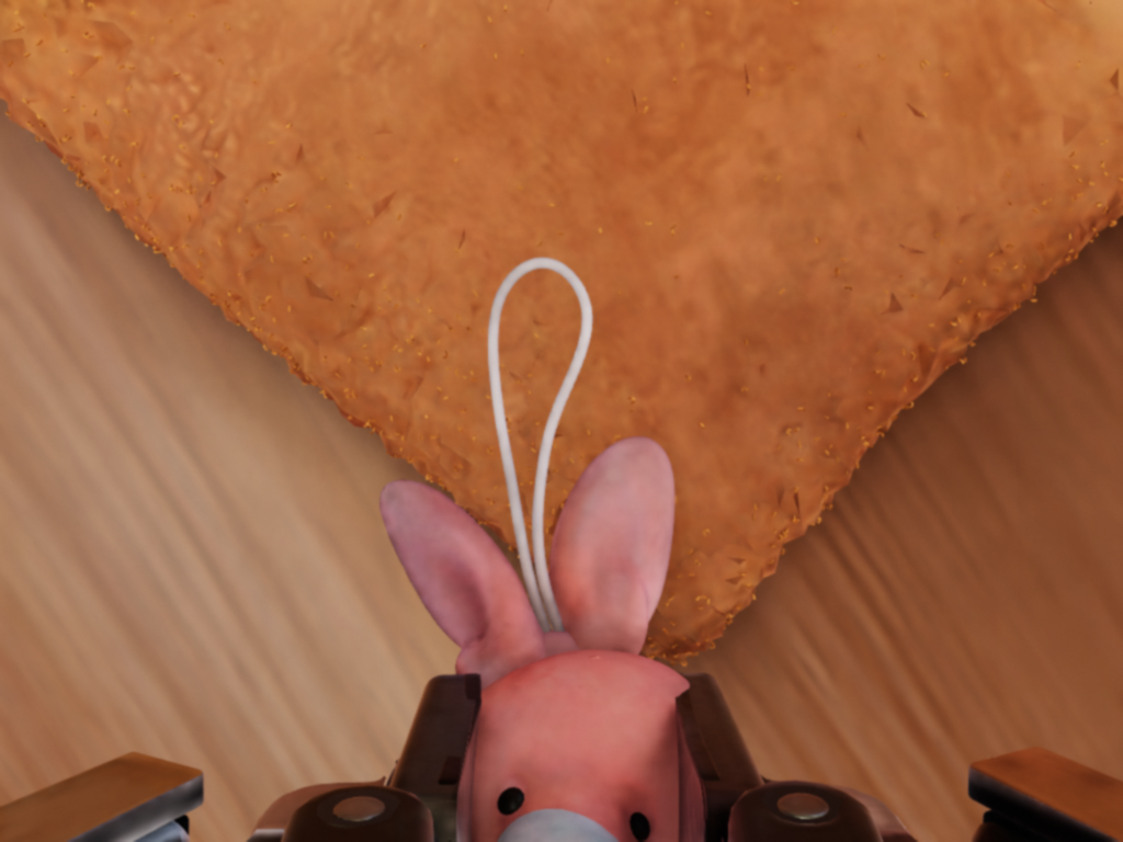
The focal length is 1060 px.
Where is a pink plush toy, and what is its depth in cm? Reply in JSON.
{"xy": [569, 759], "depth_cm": 11.3}
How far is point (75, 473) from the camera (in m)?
0.204
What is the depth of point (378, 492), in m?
0.205
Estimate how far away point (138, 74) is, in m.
0.176
